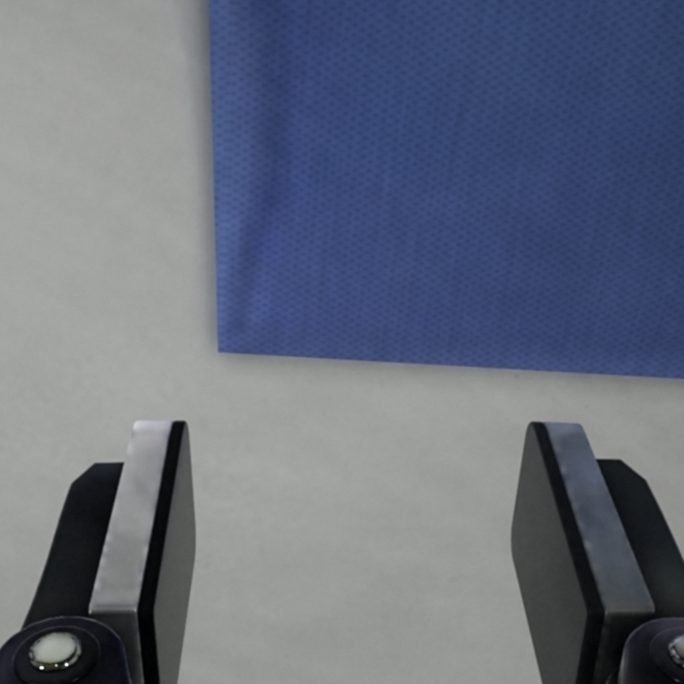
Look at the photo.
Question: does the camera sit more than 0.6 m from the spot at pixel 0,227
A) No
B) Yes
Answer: A) No

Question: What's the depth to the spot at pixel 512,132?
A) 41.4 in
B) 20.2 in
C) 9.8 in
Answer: C) 9.8 in

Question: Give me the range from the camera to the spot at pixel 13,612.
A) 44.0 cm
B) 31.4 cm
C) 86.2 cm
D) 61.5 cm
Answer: B) 31.4 cm

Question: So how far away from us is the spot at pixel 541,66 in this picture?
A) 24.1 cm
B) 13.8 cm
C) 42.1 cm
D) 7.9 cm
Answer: A) 24.1 cm

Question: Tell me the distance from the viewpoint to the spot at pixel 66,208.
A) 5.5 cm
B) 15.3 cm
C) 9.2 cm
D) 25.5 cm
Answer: D) 25.5 cm

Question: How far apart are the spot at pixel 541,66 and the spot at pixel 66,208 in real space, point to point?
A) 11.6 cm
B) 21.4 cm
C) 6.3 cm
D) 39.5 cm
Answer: A) 11.6 cm

